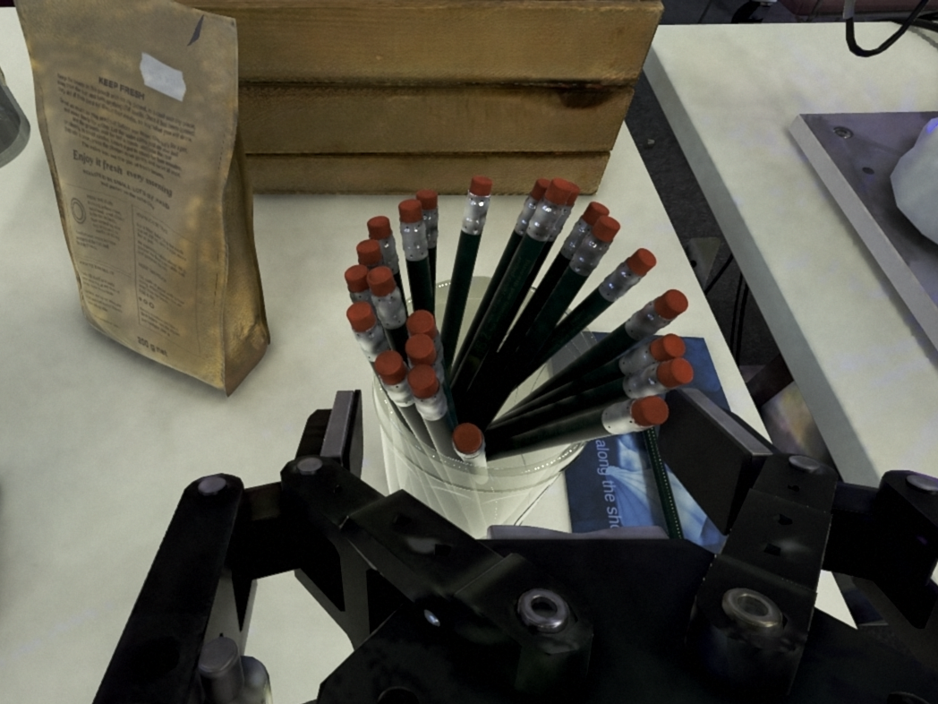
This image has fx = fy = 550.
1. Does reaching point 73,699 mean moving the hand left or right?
Left.
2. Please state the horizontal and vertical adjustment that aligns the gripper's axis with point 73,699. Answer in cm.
Left 18.1 centimetres; down 16.4 centimetres.
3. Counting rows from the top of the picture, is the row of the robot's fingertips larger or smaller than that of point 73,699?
Smaller.
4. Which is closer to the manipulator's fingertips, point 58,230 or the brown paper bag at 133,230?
The brown paper bag at 133,230.
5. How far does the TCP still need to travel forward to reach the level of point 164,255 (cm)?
12.9 centimetres.
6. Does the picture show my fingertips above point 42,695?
Yes.
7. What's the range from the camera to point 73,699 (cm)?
25.2 centimetres.
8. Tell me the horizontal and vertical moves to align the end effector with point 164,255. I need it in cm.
Left 15.5 centimetres; up 1.9 centimetres.
